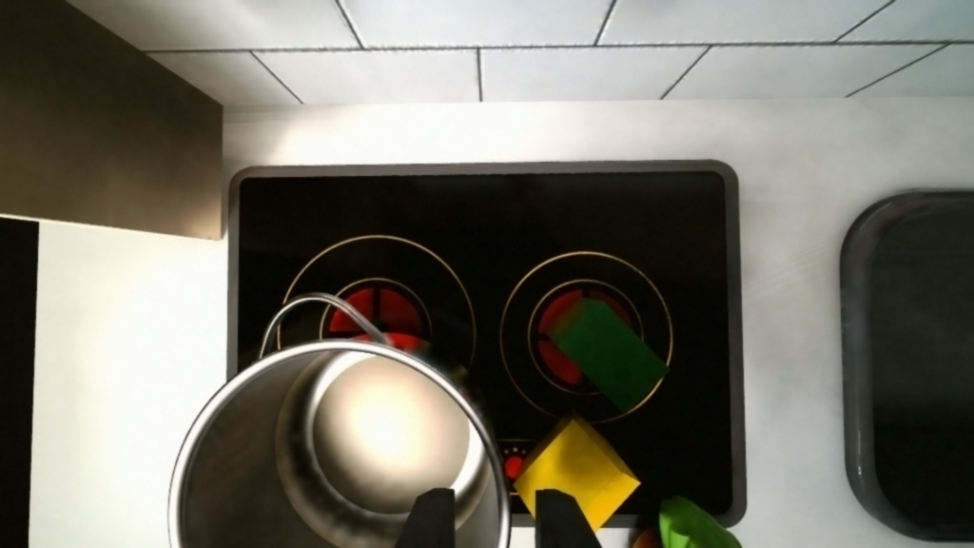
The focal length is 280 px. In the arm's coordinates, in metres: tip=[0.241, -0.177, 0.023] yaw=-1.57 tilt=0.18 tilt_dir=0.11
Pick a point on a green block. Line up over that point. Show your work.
Green block: pixel (621, 376)
Where the gripper would land: (494, 454)
Gap right in the picture ≈ 0.051 m
Gap up in the picture ≈ 0.044 m
Picture right, in the arm's axes = (cos(yaw), sin(yaw)) = (cos(-1.57), sin(-1.57)) = (0.001, -1.000)
Picture up, in the arm's axes = (-sin(yaw), cos(yaw)) = (1.000, 0.001)
Move = gap right × picture right + gap up × picture up = 0.051 × (0.001, -1.000) + 0.044 × (1.000, 0.001) = (0.044, -0.051) m
New position = tip + move = (0.241, -0.177) + (0.044, -0.051) = (0.285, -0.228) m
Length of the move = √(0.044² + (-0.051)²) = 0.067 m
Lined up before the move (within 0.02 m)? 0.067 ≥ 0.02, so no
